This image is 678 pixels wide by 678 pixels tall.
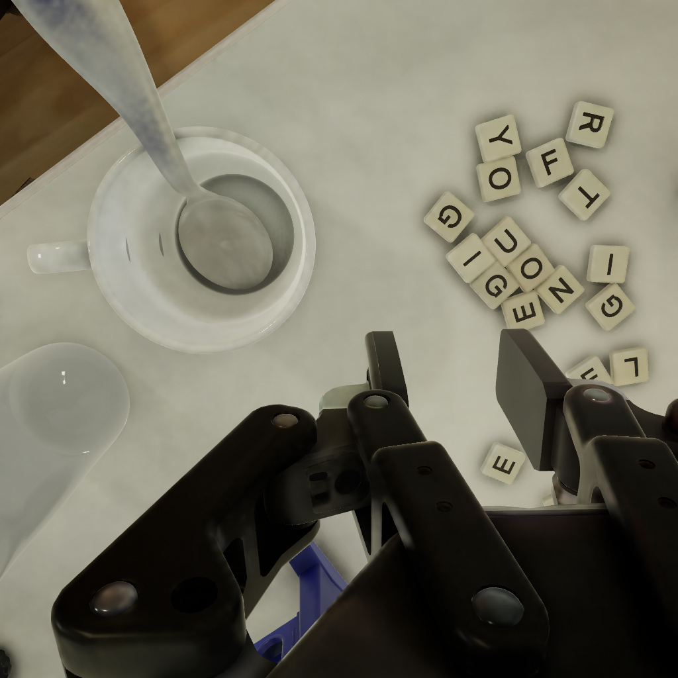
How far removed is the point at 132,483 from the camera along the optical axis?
347mm

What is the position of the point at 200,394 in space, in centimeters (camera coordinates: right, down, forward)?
(-7.6, 3.0, 33.8)

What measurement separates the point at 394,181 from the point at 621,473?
247mm

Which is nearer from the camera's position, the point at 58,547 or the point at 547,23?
the point at 547,23

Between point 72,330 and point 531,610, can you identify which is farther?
point 72,330

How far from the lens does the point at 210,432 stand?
34.3 centimetres

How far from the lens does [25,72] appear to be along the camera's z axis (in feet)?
2.849

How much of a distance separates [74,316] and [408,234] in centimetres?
18.2

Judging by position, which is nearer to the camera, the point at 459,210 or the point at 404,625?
the point at 404,625

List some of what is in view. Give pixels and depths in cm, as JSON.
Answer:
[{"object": "silver spoon", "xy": [239, 259], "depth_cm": 30.9}]

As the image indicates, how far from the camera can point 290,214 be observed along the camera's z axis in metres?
0.307

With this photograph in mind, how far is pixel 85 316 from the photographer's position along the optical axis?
0.326 m

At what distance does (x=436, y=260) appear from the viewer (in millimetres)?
328

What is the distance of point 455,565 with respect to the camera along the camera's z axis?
7.7 centimetres

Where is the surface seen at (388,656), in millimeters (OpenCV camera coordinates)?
(6, 38, 73)

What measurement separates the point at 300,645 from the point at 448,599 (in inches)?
0.76

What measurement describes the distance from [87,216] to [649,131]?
293mm

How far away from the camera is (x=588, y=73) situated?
0.311 m
